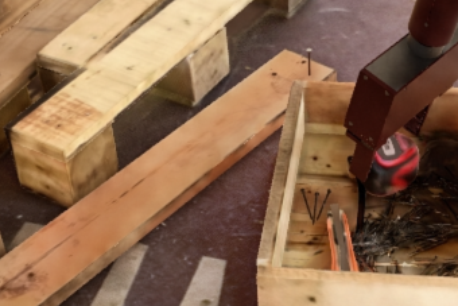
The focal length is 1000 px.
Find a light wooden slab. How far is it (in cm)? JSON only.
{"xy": [182, 58], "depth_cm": 125.3}
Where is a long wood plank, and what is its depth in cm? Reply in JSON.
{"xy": [155, 188], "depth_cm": 116.6}
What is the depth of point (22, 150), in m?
1.141
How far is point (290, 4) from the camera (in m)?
1.467
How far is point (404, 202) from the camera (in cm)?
112.2
